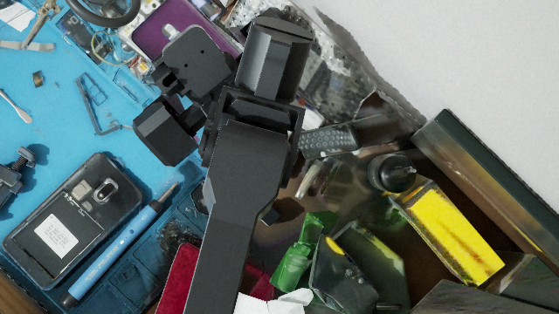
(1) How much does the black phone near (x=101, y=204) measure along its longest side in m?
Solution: Maybe 0.145 m.
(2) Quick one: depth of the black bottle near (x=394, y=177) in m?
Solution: About 1.074 m from the camera.
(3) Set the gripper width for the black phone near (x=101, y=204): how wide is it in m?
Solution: roughly 0.073 m
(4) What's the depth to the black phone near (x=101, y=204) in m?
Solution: Estimated at 1.176 m.
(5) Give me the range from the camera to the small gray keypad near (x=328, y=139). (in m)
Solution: Approximately 1.155 m.
